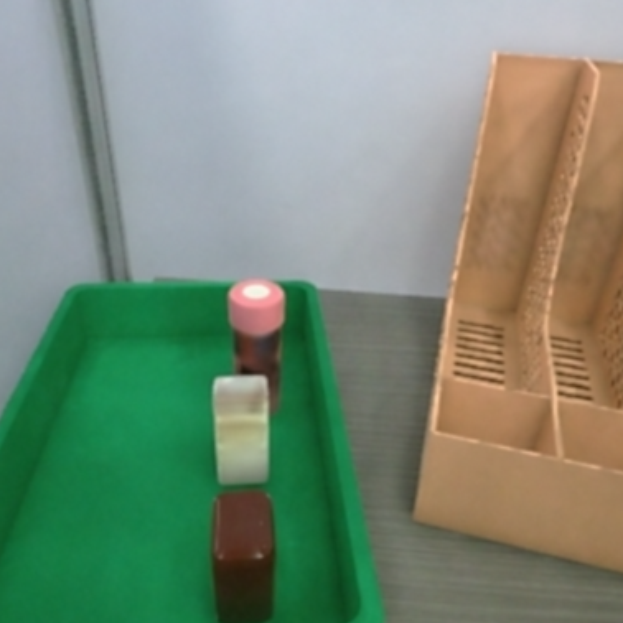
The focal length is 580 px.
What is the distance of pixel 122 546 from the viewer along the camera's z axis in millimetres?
397

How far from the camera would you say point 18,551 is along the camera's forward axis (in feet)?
1.28

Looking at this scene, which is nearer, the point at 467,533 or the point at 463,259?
the point at 467,533

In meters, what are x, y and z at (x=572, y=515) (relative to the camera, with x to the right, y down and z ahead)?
(0.171, 0.134, 0.384)

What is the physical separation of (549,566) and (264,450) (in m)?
0.21

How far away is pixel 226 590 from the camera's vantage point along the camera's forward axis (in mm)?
325

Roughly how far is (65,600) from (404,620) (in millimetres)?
213

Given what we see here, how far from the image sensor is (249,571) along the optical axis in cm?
31.8

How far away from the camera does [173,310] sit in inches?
23.29

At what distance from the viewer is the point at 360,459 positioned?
0.48 meters

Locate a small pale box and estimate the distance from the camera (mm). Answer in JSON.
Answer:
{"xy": [251, 459], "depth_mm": 430}

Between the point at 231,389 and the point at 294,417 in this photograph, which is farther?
the point at 294,417

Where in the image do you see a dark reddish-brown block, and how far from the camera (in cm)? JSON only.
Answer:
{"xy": [234, 572], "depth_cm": 31.7}

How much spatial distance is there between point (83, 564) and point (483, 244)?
19.18 inches

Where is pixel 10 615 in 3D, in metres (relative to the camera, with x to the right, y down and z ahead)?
(-0.185, 0.187, 0.353)

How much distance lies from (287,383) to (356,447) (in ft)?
0.33

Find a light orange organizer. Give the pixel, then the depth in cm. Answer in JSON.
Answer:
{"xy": [562, 473], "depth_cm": 36.9}

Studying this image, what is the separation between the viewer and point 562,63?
0.53 m

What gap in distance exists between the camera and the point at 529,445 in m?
0.44

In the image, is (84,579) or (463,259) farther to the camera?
(463,259)
